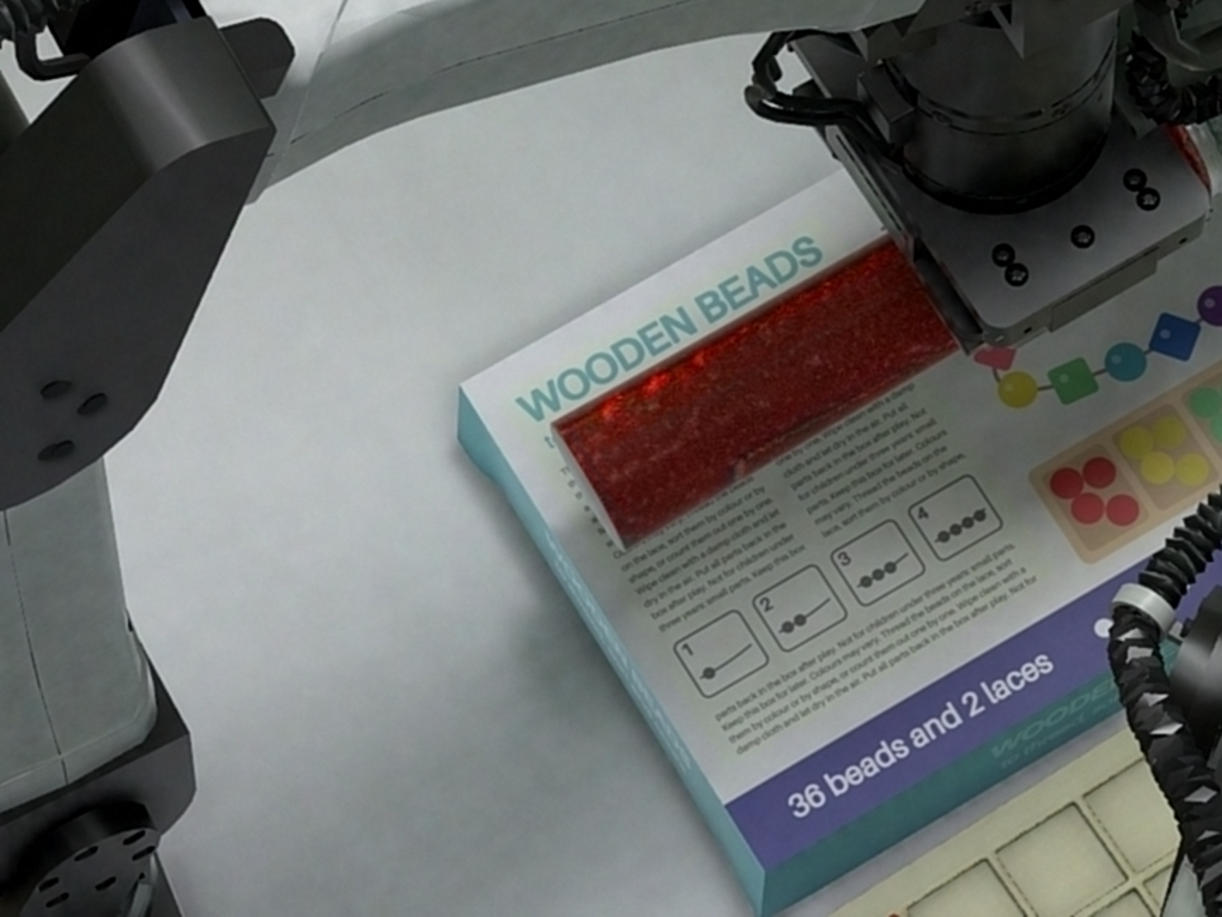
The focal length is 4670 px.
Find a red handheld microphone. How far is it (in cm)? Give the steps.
Position in the image: (645, 457)
Edge pixels: (716, 328), (790, 452)
Apparent size = √((790 − 716)² + (452 − 328)²) = 144 px
Physical size ≈ 3.7 cm
Distance = focal length × physical size ÷ apparent size = 4670 × 3.7 ÷ 144 = 120.0 cm
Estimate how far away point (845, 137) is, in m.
1.16
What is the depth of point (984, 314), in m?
1.13
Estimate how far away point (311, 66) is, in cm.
87.0
